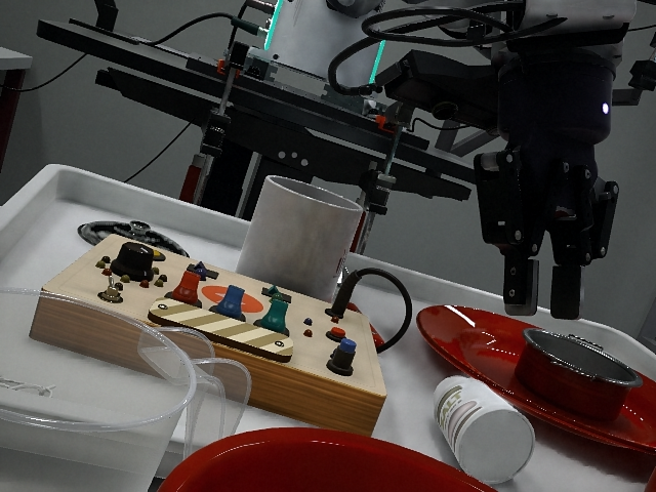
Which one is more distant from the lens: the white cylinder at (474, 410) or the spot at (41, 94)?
Between the white cylinder at (474, 410) and the spot at (41, 94), the object deeper in the scene is the spot at (41, 94).
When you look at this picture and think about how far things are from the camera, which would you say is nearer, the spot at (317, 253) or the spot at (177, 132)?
Looking at the spot at (317, 253) and the spot at (177, 132), what sits nearer the lens is the spot at (317, 253).
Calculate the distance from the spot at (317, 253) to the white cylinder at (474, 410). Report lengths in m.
The white cylinder at (474, 410) lies at a distance from the spot at (317, 253) of about 0.19 meters.
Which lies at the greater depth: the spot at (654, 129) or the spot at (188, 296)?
For the spot at (654, 129) versus the spot at (188, 296), the deeper object is the spot at (654, 129).
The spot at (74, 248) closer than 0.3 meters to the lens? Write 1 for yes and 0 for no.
0
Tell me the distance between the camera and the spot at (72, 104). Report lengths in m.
Measured from the camera, the spot at (72, 104) is 2.00 meters away.
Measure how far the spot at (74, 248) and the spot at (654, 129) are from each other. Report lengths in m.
A straight line from the spot at (74, 248) to the spot at (654, 129) would be 2.08 meters long.
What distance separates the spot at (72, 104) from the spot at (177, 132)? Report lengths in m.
Measured in 3D, the distance from the spot at (72, 104) to the spot at (177, 132) is 0.29 meters.
